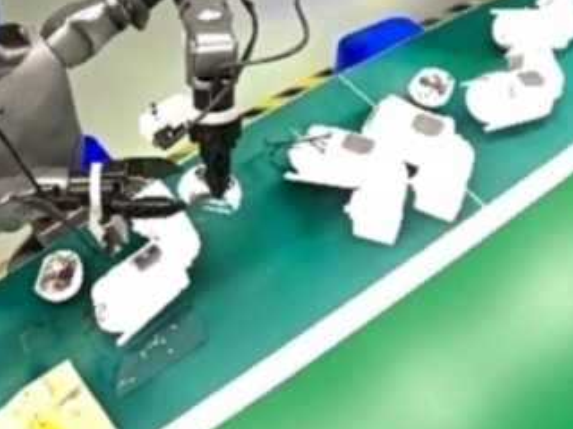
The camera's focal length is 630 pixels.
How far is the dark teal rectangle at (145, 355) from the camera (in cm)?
86.3
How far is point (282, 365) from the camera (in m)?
0.80
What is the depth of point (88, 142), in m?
1.45
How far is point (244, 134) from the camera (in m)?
1.03
